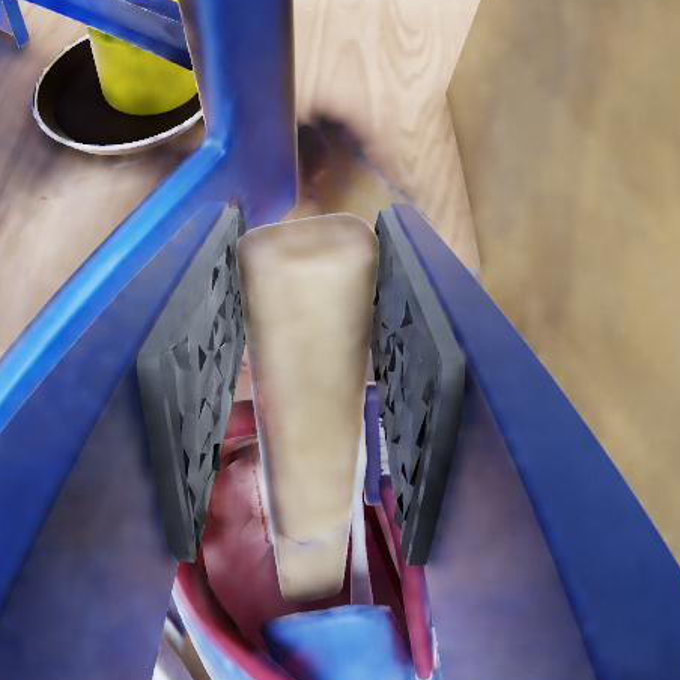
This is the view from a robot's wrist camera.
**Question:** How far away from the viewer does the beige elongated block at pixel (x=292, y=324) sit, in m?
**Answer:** 0.082 meters

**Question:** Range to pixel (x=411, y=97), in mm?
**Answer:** 314 millimeters

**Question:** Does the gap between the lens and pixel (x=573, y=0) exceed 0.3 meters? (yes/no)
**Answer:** No

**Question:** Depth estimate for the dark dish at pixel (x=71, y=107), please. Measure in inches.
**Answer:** 10.7 inches

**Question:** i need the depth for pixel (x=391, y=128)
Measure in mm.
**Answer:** 300 millimeters

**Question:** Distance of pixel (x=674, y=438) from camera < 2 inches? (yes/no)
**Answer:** No

